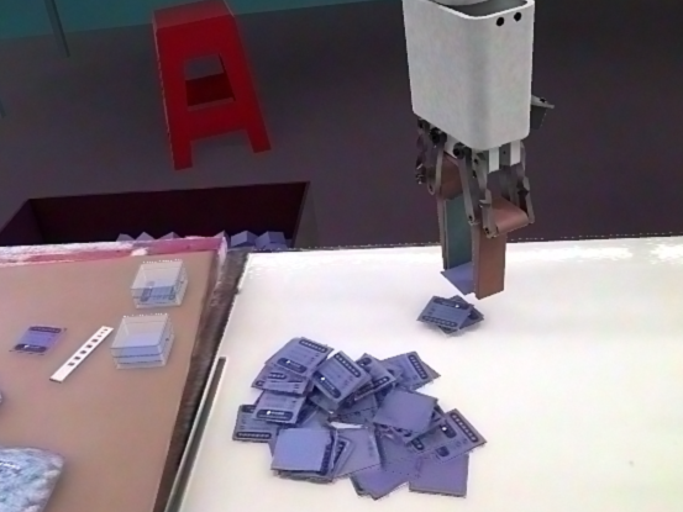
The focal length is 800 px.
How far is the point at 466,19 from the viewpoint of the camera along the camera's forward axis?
0.434 m

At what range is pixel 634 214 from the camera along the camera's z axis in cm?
209.1

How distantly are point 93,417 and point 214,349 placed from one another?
0.108m

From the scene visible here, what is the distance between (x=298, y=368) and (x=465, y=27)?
0.810ft

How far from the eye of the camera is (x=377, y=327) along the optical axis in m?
0.602

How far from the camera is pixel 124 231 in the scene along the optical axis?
1425 millimetres

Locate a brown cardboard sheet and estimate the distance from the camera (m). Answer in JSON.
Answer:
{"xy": [89, 490], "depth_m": 0.470}

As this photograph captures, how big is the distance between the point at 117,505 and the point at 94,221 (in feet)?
3.385

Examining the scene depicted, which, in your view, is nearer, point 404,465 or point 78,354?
point 404,465

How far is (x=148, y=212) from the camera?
4.586ft

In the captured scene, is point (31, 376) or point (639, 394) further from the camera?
point (31, 376)

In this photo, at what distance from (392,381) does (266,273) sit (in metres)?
0.180

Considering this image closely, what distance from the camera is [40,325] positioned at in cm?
61.0

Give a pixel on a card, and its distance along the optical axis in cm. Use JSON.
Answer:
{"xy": [304, 355], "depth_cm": 55.4}

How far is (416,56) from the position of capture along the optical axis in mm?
499

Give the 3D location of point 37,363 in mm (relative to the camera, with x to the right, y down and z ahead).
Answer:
(-222, 78, 574)

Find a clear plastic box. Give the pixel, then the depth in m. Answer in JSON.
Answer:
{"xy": [130, 337], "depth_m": 0.556}

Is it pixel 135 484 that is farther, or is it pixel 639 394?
pixel 639 394

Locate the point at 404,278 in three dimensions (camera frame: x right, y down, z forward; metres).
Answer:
(0.049, 0.017, 0.650)

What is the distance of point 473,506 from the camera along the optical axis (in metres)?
0.462
